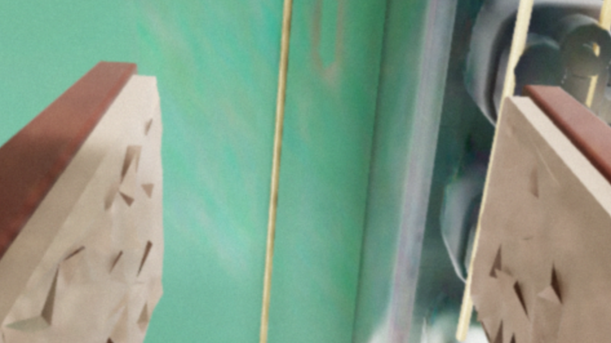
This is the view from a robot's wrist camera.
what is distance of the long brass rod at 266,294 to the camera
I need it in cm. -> about 23.9 cm
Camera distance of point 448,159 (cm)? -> about 18.6 cm
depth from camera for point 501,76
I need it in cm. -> about 15.1 cm
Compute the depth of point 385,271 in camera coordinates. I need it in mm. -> about 184 mm
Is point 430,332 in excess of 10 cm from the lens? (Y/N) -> Y
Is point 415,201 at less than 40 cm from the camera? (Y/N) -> Y
